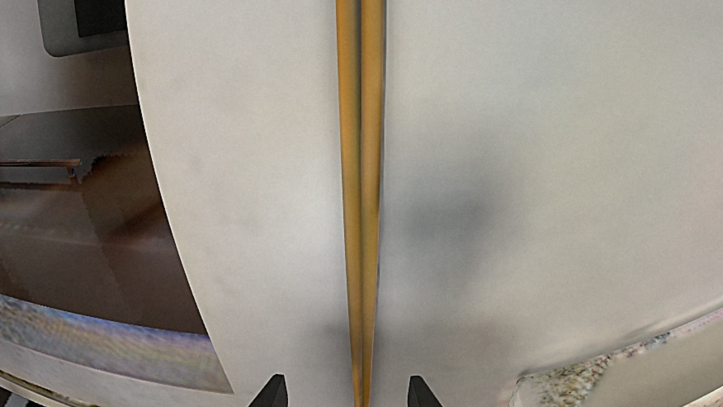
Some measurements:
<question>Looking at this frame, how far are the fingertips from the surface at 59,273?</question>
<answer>37.0 cm in a straight line.</answer>
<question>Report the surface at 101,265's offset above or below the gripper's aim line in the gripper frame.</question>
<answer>It's 10.5 cm down in the gripper's frame.</answer>
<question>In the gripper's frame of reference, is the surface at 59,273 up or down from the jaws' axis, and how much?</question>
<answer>Go 10.8 cm down.</answer>
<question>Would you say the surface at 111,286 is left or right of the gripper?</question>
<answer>Should be left.</answer>
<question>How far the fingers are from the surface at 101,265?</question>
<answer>The gap is 34.4 cm.</answer>
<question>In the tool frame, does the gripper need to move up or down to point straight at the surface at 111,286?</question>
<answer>You'd move down.</answer>
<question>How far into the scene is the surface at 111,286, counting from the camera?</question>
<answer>Estimated at 31.2 cm.</answer>
